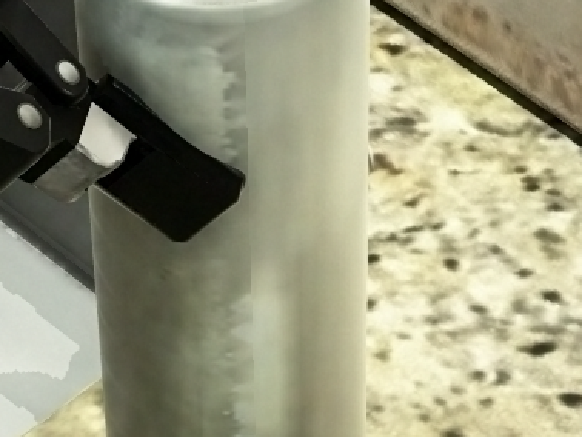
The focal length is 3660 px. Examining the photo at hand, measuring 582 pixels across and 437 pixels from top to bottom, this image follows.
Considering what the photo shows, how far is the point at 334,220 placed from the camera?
767 mm

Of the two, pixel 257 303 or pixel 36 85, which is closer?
pixel 36 85

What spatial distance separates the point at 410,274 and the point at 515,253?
0.095 feet

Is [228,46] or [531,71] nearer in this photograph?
[228,46]

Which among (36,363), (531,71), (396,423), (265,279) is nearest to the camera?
(265,279)

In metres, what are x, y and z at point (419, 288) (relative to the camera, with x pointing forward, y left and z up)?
(0.962, -0.034, -0.018)

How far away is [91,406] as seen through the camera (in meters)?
0.935

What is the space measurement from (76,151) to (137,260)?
56mm

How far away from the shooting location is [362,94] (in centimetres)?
75.4

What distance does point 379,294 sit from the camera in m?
0.961

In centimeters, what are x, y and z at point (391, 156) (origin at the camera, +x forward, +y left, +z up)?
(99.4, -2.7, 1.7)

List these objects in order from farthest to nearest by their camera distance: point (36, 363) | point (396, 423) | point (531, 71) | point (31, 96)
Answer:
point (36, 363) → point (531, 71) → point (396, 423) → point (31, 96)

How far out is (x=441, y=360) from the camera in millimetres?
945

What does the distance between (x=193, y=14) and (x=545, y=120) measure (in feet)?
1.006

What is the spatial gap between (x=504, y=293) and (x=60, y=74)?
266 millimetres

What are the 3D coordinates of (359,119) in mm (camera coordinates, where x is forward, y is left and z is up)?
(757, -14, 21)

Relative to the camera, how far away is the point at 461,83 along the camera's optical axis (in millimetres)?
1013

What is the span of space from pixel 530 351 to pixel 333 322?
0.167 m

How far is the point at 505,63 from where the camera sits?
1002mm

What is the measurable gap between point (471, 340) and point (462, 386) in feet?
0.052

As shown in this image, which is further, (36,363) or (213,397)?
(36,363)

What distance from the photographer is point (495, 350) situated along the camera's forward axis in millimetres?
948

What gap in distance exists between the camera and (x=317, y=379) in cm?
79.9
